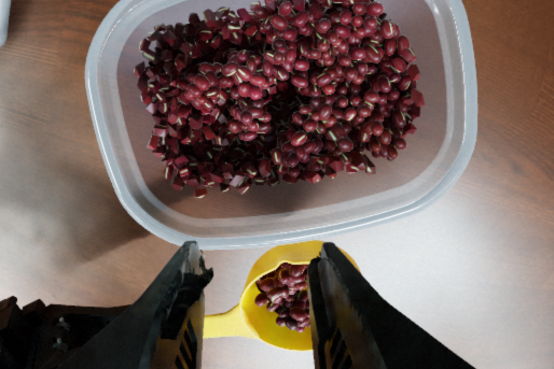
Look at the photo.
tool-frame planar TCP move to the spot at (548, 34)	0.21 m right; 0.07 m up
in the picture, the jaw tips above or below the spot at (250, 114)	below
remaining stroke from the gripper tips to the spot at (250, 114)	0.07 m
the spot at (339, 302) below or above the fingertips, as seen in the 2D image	below
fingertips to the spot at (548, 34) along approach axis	0.12 m
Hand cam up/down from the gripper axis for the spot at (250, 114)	up
